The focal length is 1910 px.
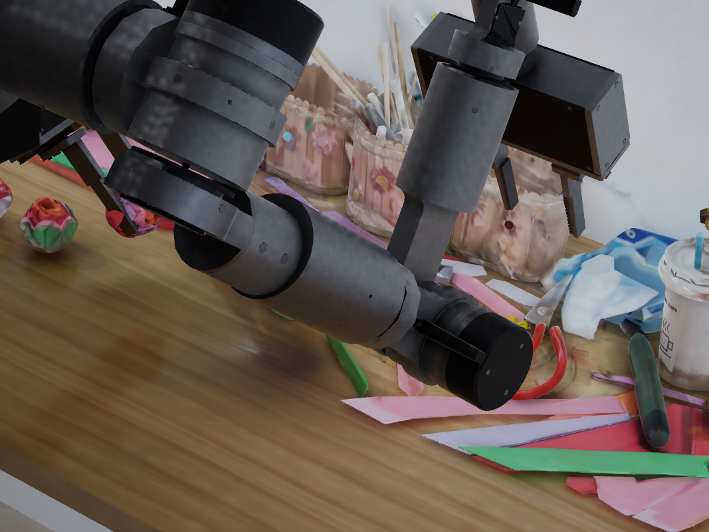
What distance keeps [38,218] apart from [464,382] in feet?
1.97

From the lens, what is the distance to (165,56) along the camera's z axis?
107.9 centimetres

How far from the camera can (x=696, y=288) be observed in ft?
5.16

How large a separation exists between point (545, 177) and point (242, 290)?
2.396ft

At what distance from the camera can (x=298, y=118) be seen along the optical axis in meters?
1.87

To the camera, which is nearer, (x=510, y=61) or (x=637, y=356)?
(x=510, y=61)

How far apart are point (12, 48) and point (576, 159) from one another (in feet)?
1.61

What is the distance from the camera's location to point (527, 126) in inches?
56.31

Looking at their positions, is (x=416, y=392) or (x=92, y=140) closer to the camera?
(x=416, y=392)

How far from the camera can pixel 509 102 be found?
51.28 inches

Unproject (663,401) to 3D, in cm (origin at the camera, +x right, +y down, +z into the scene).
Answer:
(25.6, 11.2, 158.3)

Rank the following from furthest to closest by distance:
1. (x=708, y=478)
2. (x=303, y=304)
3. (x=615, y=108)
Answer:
(x=708, y=478)
(x=615, y=108)
(x=303, y=304)

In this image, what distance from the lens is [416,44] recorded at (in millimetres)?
1447

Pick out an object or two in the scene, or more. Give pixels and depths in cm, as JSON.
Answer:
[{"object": "white tissue", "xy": [586, 288], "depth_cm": 172.4}, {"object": "white rod", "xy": [397, 98], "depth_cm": 174.8}]

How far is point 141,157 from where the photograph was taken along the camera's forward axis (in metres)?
1.04

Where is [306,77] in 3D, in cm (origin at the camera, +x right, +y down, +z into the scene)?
(-4.9, -19.2, 194.6)

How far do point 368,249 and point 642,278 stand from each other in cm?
59.2

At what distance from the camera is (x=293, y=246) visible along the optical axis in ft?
3.68
